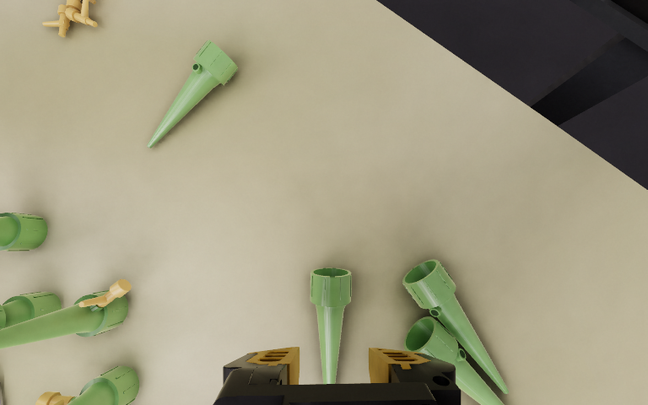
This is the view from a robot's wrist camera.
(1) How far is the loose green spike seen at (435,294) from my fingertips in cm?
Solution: Approximately 7.8 centimeters
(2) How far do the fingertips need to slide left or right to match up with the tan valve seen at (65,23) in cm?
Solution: Left 25.1 centimeters
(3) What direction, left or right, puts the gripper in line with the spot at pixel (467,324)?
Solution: Right
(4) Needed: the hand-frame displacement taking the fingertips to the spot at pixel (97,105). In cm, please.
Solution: Left 21.4 centimeters, up 18.8 centimeters, forward 7.9 centimeters
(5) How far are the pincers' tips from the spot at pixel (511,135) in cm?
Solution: Approximately 22.0 centimeters
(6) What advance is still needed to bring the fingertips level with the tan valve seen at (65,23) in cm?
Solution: Approximately 8.5 centimeters
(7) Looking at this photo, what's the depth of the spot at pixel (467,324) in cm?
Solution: Approximately 19.0 centimeters
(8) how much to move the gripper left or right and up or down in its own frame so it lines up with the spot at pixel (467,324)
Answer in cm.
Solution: Right 9.2 centimeters, up 1.4 centimeters
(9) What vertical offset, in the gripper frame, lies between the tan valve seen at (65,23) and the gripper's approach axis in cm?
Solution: Up 26.9 centimeters
